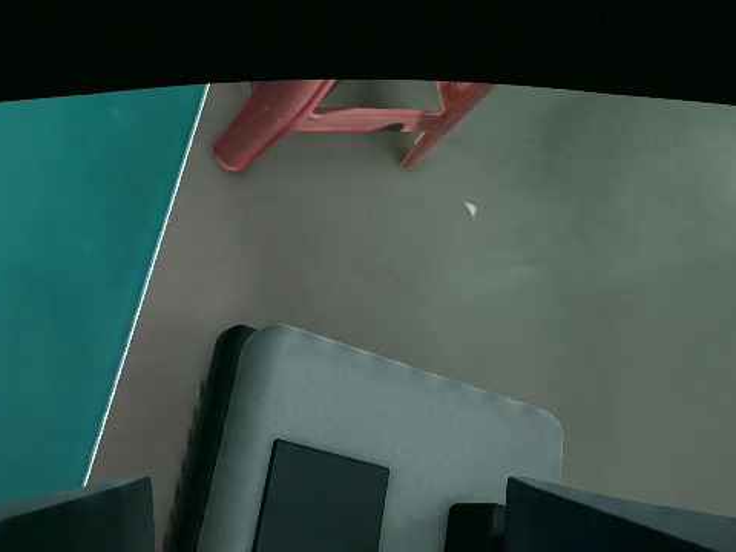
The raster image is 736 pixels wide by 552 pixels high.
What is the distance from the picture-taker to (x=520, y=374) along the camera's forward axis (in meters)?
1.367

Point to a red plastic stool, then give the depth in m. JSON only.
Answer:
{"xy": [258, 123], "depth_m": 1.080}

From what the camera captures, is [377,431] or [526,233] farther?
[526,233]

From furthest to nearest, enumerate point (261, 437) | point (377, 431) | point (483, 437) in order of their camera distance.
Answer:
point (483, 437), point (377, 431), point (261, 437)

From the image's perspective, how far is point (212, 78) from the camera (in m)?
0.017

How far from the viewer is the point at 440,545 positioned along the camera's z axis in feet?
3.207

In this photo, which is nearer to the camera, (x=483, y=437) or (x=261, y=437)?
(x=261, y=437)

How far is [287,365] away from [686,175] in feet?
3.733

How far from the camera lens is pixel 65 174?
0.306 meters

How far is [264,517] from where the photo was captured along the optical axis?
0.865 meters

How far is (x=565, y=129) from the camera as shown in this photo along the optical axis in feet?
5.137

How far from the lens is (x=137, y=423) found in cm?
102.2

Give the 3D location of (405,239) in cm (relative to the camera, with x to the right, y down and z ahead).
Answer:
(5.9, -5.7, 130.8)

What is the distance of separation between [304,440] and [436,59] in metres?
0.921

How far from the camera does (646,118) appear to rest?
5.588ft

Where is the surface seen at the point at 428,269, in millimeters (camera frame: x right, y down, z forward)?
(96, -11, 1318)

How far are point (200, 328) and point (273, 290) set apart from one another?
124mm

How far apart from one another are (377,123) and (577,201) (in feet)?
1.771
